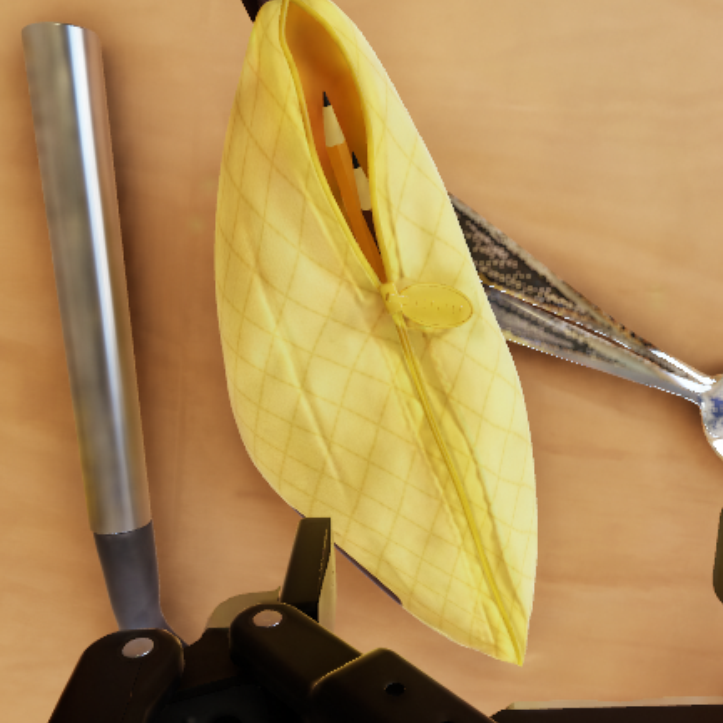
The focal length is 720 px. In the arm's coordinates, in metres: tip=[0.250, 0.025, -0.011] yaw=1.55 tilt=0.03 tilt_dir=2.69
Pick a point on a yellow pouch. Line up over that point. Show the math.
Yellow pouch: at (403, 364)
Going straight down, the gripper lands at: (485, 462)
Error right in the picture ≈ -0.025 m
Error up in the picture ≈ 0.030 m
Picture right, in the arm's axes = (cos(yaw), sin(yaw)) = (cos(1.55), sin(1.55)) = (0.021, 1.000)
Picture up, in the arm's axes = (-sin(yaw), cos(yaw)) = (-1.000, 0.021)
Move = error right × picture right + error up × picture up = -0.025 × (0.021, 1.000) + 0.030 × (-1.000, 0.021) = (-0.031, -0.024) m
New position = tip + move = (0.250, 0.025) + (-0.031, -0.024) = (0.219, 0.001) m
Length of the move = √((-0.031)² + (-0.024)²) = 0.039 m
Already lined up (within 0.02 m)? 0.039 ≥ 0.02, so no
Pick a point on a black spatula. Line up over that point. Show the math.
Black spatula: at (70, 121)
Going straight down, the gripper lands at: (485, 462)
Error right in the picture ≈ -0.121 m
Error up in the picture ≈ 0.100 m
Picture right, in the arm's axes = (cos(yaw), sin(yaw)) = (cos(1.55), sin(1.55)) = (0.021, 1.000)
Picture up, in the arm's axes = (-sin(yaw), cos(yaw)) = (-1.000, 0.021)
Move = error right × picture right + error up × picture up = -0.121 × (0.021, 1.000) + 0.100 × (-1.000, 0.021) = (-0.103, -0.119) m
New position = tip + move = (0.250, 0.025) + (-0.103, -0.119) = (0.147, -0.094) m
Length of the move = √((-0.103)² + (-0.119)²) = 0.157 m
Already lined up (within 0.02 m)? 0.157 ≥ 0.02, so no
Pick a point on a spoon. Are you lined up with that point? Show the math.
Spoon: at (513, 274)
Going straight down, the gripper lands at: (485, 462)
Error right in the picture ≈ 0.016 m
Error up in the picture ≈ 0.052 m
Picture right, in the arm's axes = (cos(yaw), sin(yaw)) = (cos(1.55), sin(1.55)) = (0.021, 1.000)
Picture up, in the arm's axes = (-sin(yaw), cos(yaw)) = (-1.000, 0.021)
Move = error right × picture right + error up × picture up = 0.016 × (0.021, 1.000) + 0.052 × (-1.000, 0.021) = (-0.052, 0.017) m
New position = tip + move = (0.250, 0.025) + (-0.052, 0.017) = (0.198, 0.042) m
Length of the move = √((-0.052)² + 0.017²) = 0.055 m
Lined up (within 0.02 m)? 0.055 ≥ 0.02, so no
